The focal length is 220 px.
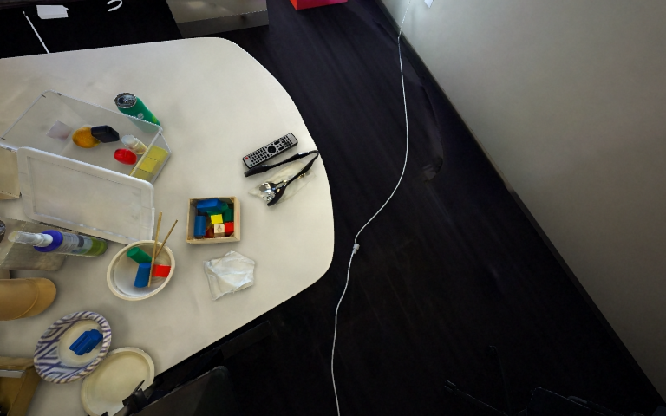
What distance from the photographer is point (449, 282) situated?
5.145 ft

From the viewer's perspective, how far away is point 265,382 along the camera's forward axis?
120.8cm

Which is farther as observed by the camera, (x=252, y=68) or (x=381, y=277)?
(x=381, y=277)

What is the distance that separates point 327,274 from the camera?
1433 mm

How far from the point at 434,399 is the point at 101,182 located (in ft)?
6.291

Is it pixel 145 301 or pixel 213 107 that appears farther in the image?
pixel 213 107

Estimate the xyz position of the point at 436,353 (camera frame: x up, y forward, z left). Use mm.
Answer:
(-948, 1414, -677)

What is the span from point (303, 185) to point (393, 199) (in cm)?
106.6

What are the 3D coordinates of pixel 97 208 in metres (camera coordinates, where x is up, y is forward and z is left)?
(-0.001, 0.595, 0.646)

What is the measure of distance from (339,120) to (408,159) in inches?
26.07

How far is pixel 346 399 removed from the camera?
49.29 inches

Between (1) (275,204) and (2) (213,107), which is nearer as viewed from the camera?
(1) (275,204)

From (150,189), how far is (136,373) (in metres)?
0.471

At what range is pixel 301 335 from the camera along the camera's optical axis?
4.279ft

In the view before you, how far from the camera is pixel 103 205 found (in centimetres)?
59.2

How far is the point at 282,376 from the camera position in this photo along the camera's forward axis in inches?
48.39

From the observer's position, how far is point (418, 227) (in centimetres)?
165.1
